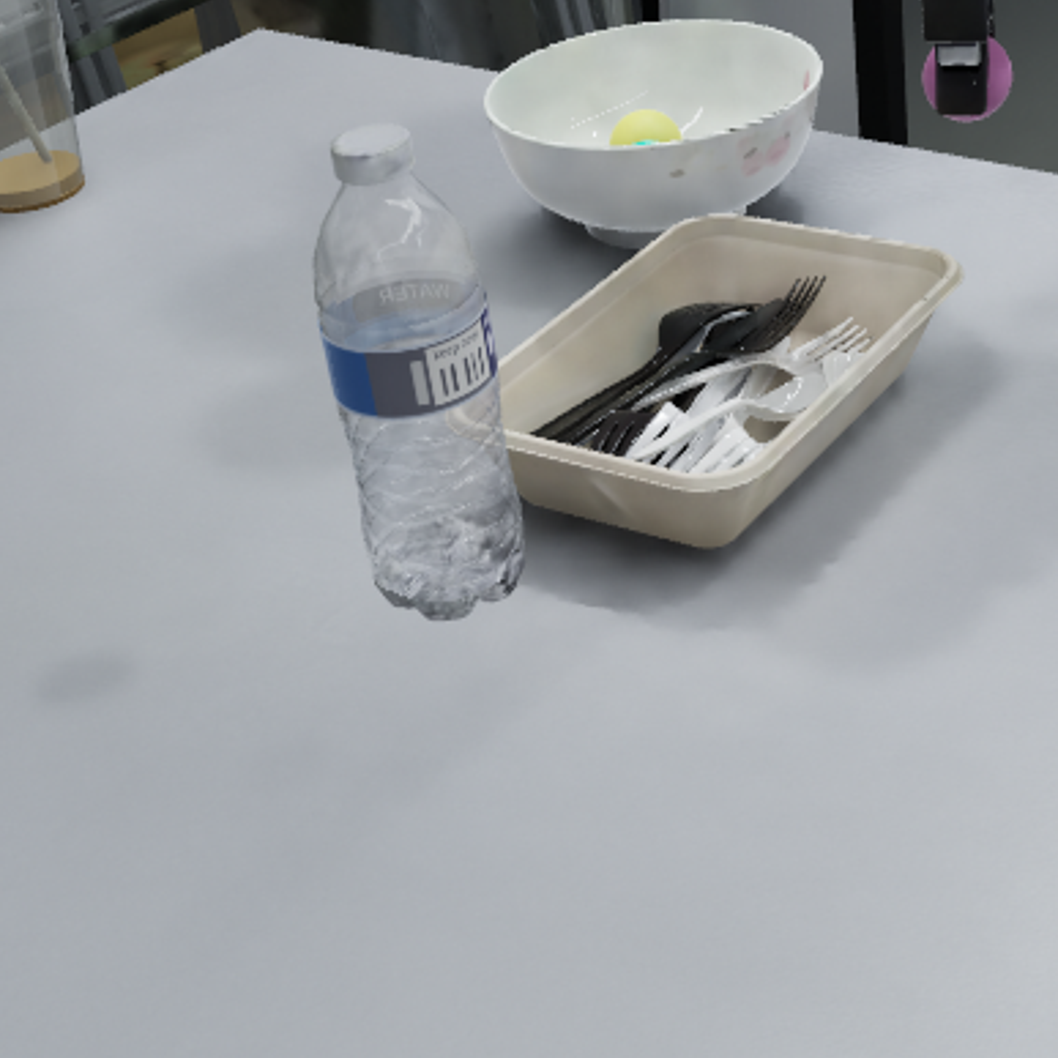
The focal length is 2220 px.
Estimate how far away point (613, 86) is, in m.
1.24
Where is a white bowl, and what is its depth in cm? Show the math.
Location: (728, 159)
Endpoints: (514, 174), (822, 71)
Span in pixels = sqrt((822 - 514)^2 + (174 - 71)^2) = 325 px
Real span: about 17.0 cm
Depth = focal length * real span / span in pixels = 2220 * 17.0 / 325 = 116.1 cm
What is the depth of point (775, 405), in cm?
99.3
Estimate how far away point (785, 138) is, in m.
1.11
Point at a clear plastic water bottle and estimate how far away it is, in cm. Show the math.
Location: (403, 263)
Endpoints: (339, 414), (500, 381)
Span in pixels = sqrt((500 - 339)^2 + (414 - 381)^2) = 164 px
Real span: about 6.2 cm
Depth = focal length * real span / span in pixels = 2220 * 6.2 / 164 = 83.9 cm
